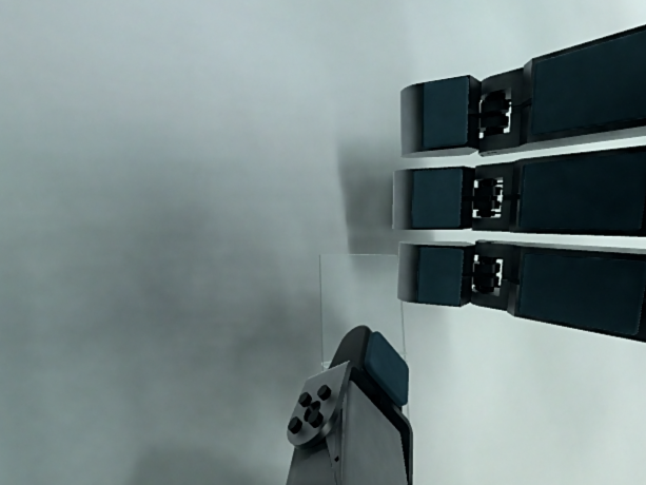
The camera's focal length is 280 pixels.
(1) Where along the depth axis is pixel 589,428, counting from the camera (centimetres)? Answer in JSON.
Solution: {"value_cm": 21.1}
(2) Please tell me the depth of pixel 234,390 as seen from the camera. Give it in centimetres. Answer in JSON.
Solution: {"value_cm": 11.7}
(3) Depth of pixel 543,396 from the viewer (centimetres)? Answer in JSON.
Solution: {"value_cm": 19.3}
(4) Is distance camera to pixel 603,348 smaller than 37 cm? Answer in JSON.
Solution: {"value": true}
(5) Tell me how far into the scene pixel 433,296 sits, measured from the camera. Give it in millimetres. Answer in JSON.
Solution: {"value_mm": 108}
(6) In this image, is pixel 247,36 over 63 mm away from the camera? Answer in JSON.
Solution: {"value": true}
